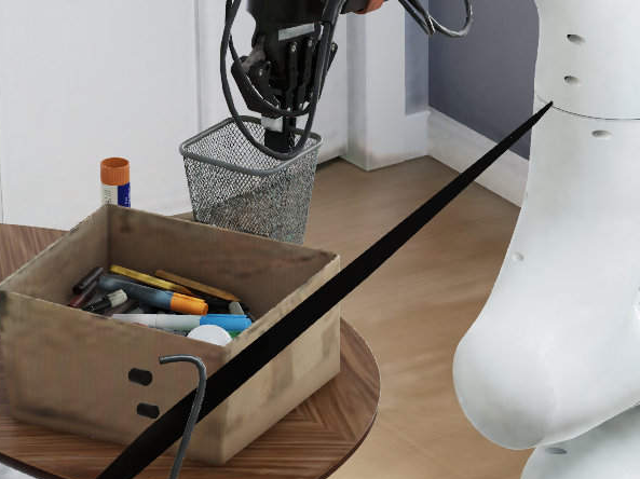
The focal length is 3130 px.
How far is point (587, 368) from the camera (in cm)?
217.9
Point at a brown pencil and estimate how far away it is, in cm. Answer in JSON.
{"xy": [216, 293], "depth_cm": 267.7}
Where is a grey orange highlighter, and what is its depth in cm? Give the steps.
Pixel: (160, 296)
Opposite edges: (98, 281), (208, 310)
Apparent span = sqrt((208 - 98)**2 + (310 - 281)**2) = 114 px
Actual span ~ 10.2 cm
Depth = focal length * actual span / apparent span = 3130 * 10.2 / 114 = 280.1 cm
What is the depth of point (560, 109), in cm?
215.3
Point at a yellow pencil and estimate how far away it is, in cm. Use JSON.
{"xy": [137, 275], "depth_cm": 269.8}
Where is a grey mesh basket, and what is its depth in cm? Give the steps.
Pixel: (193, 156)
Opposite edges: (184, 165), (311, 189)
Apparent span = sqrt((311 - 184)**2 + (189 - 165)**2) = 129 px
Actual span ~ 11.5 cm
Depth = focal length * actual span / apparent span = 3130 * 11.5 / 129 = 279.0 cm
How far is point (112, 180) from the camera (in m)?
2.802
